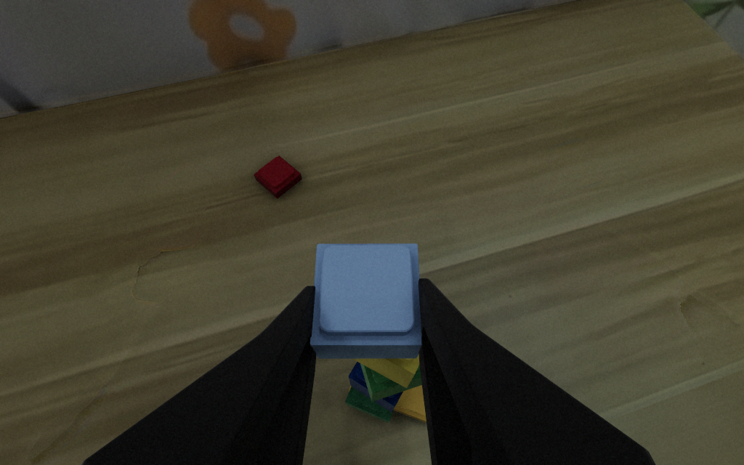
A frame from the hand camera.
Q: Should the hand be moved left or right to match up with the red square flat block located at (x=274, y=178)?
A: Left
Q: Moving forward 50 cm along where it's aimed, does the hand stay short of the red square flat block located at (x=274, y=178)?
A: No
